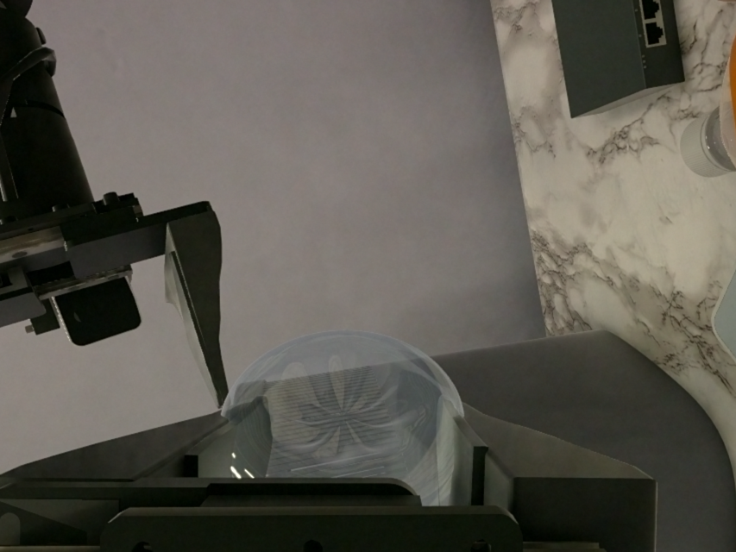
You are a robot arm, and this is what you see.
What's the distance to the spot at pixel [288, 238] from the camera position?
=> About 69.3cm
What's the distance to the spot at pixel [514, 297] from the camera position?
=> About 71.8cm
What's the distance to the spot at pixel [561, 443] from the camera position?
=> About 11.7cm
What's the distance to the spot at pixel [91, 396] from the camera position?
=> About 68.4cm
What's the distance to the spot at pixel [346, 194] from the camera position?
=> About 69.6cm
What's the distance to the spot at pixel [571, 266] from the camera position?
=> About 59.1cm
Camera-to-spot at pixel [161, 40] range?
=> About 66.9cm
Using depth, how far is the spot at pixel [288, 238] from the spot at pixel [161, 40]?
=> About 23.3cm
